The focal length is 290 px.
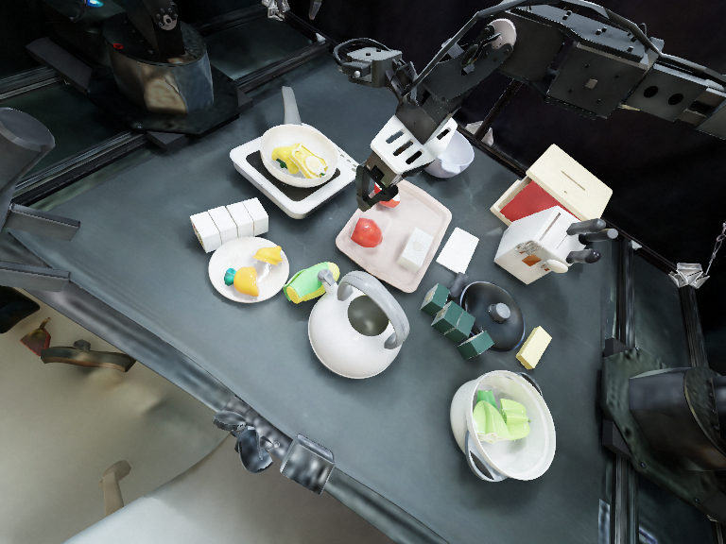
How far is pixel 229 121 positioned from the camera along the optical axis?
19.31 inches

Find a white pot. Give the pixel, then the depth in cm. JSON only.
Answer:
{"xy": [511, 455], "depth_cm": 38.4}

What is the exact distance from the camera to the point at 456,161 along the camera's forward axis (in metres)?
0.643

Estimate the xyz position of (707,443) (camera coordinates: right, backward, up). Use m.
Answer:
(0.433, -0.370, -0.216)

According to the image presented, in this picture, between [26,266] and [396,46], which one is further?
[396,46]

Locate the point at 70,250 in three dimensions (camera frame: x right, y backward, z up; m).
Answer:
(-0.348, -0.350, 0.025)

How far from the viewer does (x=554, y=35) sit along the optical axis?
214 millimetres

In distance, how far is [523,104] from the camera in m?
0.634

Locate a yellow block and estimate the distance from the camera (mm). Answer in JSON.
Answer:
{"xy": [532, 354], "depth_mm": 463}

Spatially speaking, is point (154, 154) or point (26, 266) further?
point (154, 154)

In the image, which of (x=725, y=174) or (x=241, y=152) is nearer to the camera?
(x=241, y=152)

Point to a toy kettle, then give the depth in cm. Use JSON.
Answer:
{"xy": [371, 319], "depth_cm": 42.1}

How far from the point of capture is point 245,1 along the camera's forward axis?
2.202 feet

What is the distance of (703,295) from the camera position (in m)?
0.663

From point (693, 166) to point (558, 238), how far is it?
0.393 meters

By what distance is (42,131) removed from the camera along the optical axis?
156 mm

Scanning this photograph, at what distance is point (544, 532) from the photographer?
1.180ft

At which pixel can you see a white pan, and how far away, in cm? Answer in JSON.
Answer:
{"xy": [289, 133], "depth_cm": 47.8}

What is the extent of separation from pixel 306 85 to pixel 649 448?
87.1cm

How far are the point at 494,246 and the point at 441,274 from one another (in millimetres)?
153

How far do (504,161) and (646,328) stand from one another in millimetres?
462

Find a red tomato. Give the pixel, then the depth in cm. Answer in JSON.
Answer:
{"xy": [365, 233], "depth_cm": 46.4}
